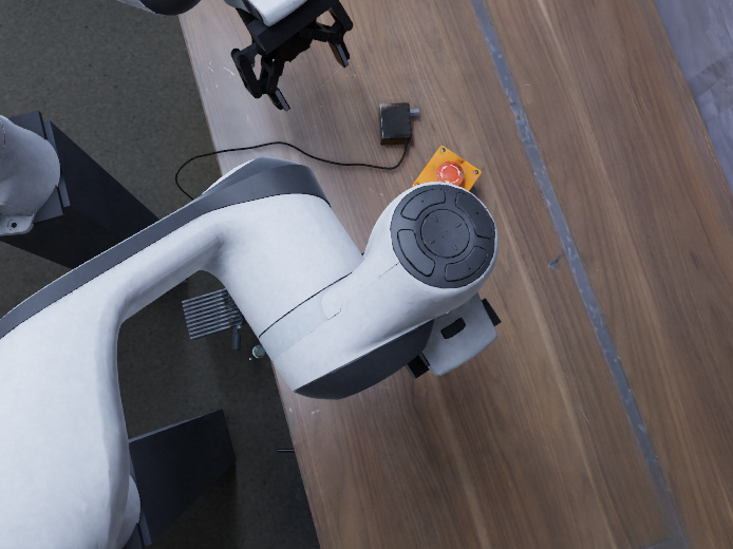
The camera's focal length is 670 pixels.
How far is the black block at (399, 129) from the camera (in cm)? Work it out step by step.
True span ≈ 6.2 cm
Opposite edges: (399, 102), (399, 144)
Apparent span = 144 − 102 = 42 px
Distance = focal length × true span / apparent span = 670 × 6.2 / 42 = 98.9 cm
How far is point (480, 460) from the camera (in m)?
0.94
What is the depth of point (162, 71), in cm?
195.7
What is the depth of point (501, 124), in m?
1.03
